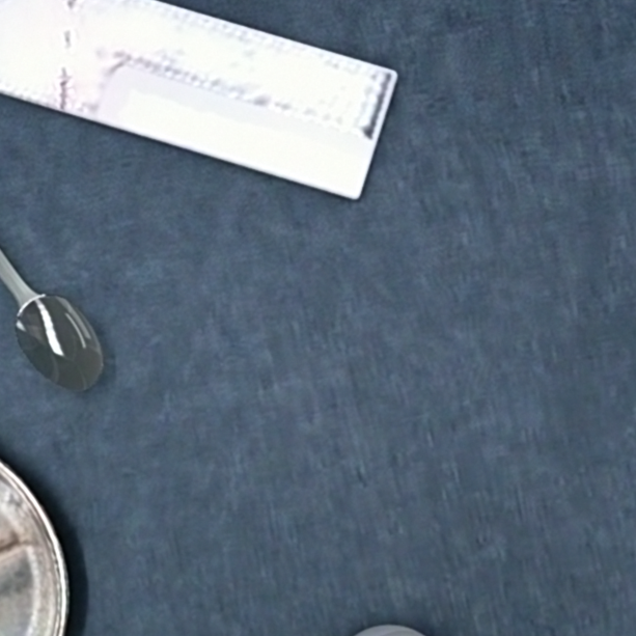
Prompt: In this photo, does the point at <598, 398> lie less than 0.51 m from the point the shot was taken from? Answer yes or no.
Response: yes

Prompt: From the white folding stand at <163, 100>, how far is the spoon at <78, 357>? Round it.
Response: approx 0.12 m

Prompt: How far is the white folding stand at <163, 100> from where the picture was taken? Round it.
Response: Looks like 0.28 m.

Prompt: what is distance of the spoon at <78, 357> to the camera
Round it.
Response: 0.26 m or so.

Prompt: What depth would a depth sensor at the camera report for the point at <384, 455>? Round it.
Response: Estimated at 0.25 m.

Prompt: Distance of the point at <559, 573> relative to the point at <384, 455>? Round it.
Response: Approximately 0.09 m.

